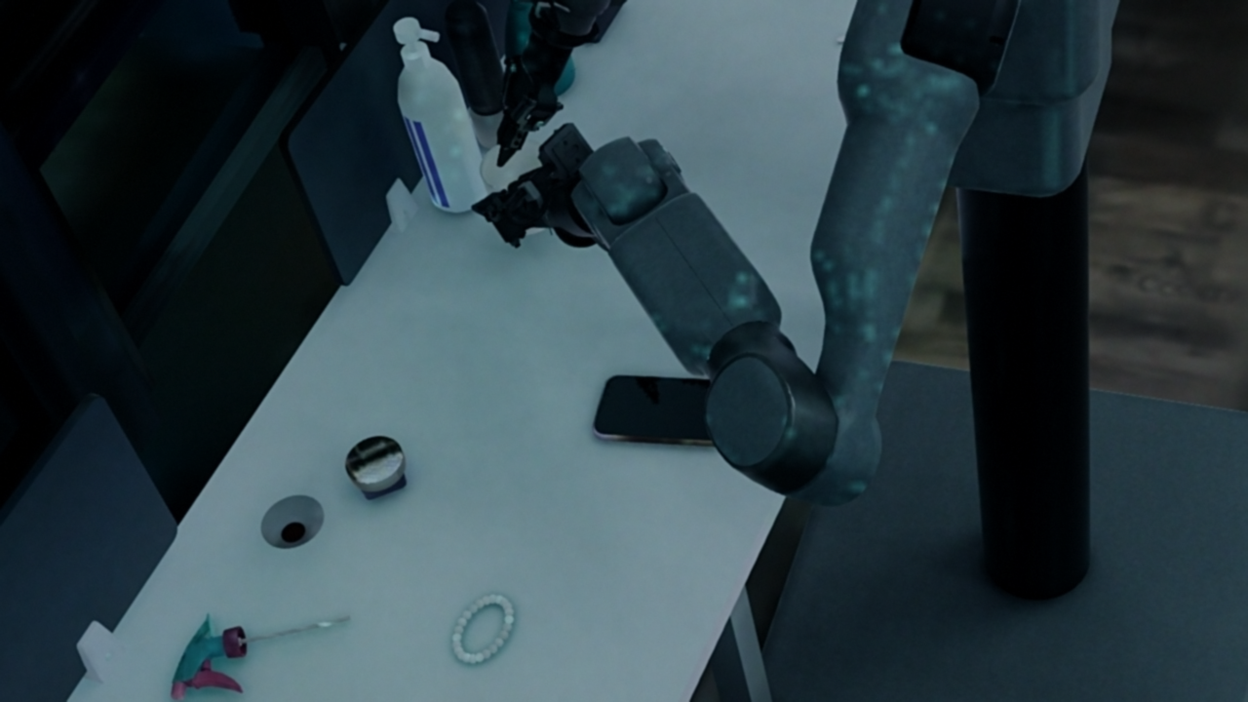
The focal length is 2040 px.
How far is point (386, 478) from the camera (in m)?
2.11
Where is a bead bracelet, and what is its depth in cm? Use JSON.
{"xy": [504, 604], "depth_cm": 201.6}
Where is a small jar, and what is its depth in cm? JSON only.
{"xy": [371, 461], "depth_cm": 212.7}
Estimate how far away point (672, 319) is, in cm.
169.0
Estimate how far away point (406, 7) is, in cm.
231.2
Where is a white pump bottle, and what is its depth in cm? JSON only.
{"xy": [443, 146], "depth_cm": 231.6}
